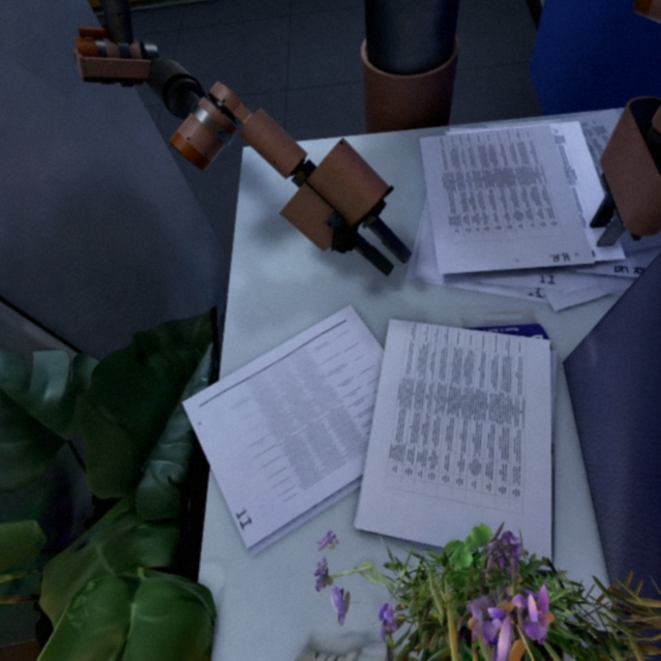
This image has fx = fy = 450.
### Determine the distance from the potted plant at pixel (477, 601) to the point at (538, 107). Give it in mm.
2043 millimeters

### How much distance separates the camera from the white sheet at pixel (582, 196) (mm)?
The depth is 693 millimeters.

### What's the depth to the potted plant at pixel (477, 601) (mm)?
Maybe 304 millimeters.

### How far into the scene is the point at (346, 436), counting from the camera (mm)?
The point at (346, 436) sits about 587 millimeters away.

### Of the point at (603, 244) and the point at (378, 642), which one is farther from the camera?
The point at (603, 244) is further away.

